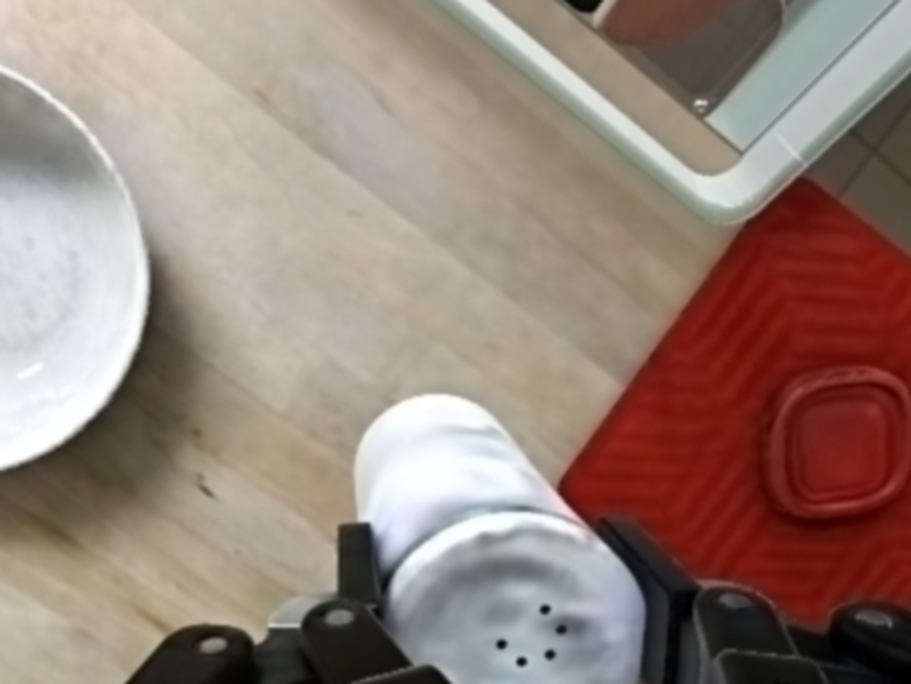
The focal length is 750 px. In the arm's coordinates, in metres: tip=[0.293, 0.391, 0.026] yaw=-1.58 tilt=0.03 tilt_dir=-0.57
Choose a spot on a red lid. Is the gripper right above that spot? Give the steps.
Red lid: at (831, 469)
Where the gripper would land: (434, 461)
Offset right in the image ~ 0.194 m
Offset up in the image ~ -0.033 m
Image right, in the arm's axes = (cos(yaw), sin(yaw)) = (cos(-1.58), sin(-1.58)) = (-0.009, -1.000)
Image up, in the arm's axes = (-sin(yaw), cos(yaw)) = (1.000, -0.009)
Move = offset right * image right + offset up * image up = 0.194 * (-0.009, -1.000) + (-0.033) * (1.000, -0.009) = (-0.035, -0.194) m
New position = tip + move = (0.293, 0.391) + (-0.035, -0.194) = (0.258, 0.197) m
Distance to move = sqrt((-0.035)**2 + (-0.194)**2) = 0.197 m
Lined up (within 0.02 m)? 0.197 >= 0.02, so no
